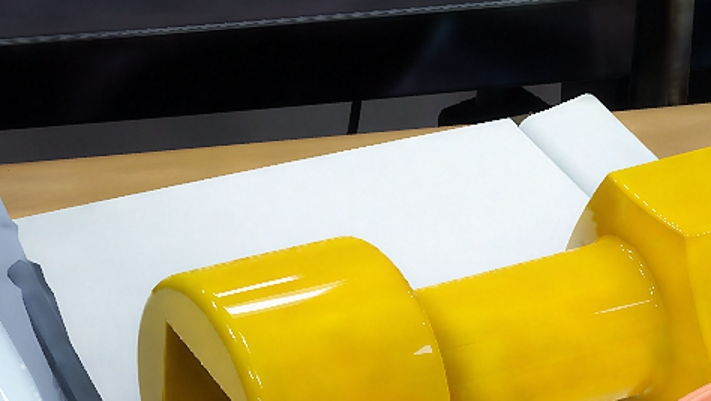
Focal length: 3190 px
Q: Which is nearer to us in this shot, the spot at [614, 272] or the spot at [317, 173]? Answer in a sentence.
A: Comparing the spot at [614, 272] and the spot at [317, 173], the smaller distance from the camera belongs to the spot at [614, 272].
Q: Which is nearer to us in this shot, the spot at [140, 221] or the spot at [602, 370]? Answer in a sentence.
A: Comparing the spot at [140, 221] and the spot at [602, 370], the smaller distance from the camera belongs to the spot at [602, 370].
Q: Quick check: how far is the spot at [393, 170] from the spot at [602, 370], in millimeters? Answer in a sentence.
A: Taking depth into account, the spot at [393, 170] and the spot at [602, 370] are 69 millimetres apart.
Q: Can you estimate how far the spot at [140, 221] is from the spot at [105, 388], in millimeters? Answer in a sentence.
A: The spot at [105, 388] and the spot at [140, 221] are 34 millimetres apart.
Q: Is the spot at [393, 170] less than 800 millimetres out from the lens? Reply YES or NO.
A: YES.
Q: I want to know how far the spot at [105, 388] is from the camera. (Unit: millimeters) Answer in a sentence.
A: From where the picture was taken, the spot at [105, 388] is about 334 millimetres away.
